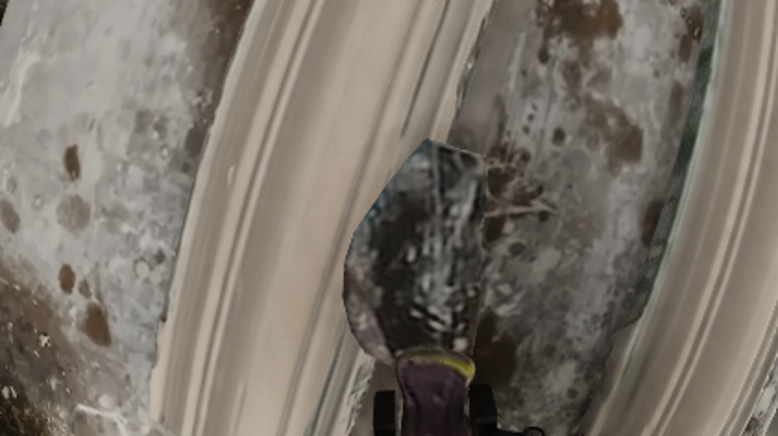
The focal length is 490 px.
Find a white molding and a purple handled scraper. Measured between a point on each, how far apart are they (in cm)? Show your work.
White molding: pixel (736, 163), depth: about 19.6 cm
Purple handled scraper: pixel (424, 215), depth: about 17.5 cm
Difference across the image: about 15.4 cm
Depth difference = 19.6 - 17.5 = 2.1 cm
Total distance = sqrt(difference across the image^2 + depth difference^2) = sqrt(15.4^2 + 2.1^2) = 15.5 cm
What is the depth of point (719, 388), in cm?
20.2
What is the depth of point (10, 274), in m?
0.241
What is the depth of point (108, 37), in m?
0.221
